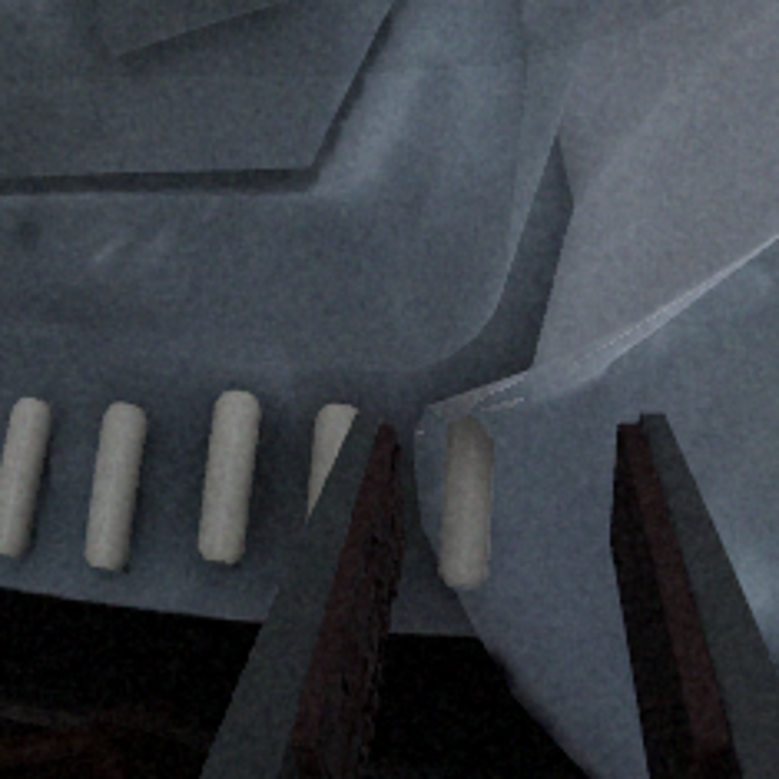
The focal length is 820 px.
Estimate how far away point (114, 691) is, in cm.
21.3
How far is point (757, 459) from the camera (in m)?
0.151
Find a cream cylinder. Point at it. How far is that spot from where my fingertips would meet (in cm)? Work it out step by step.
Where the fingertips would meet: at (510, 483), depth: about 11.1 cm
Cream cylinder: at (455, 535), depth: about 13.8 cm
Ahead = object depth - fingertip depth = 13.8 - 11.1 = 2.7 cm
Right of the fingertips: about -0.9 cm
Down from the fingertips: about 1.4 cm
Straight-line distance = sqrt(ahead^2 + right^2 + down^2) = sqrt(2.7^2 + (-0.9)^2 + 1.4^2) = 3.2 cm
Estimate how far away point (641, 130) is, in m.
0.126
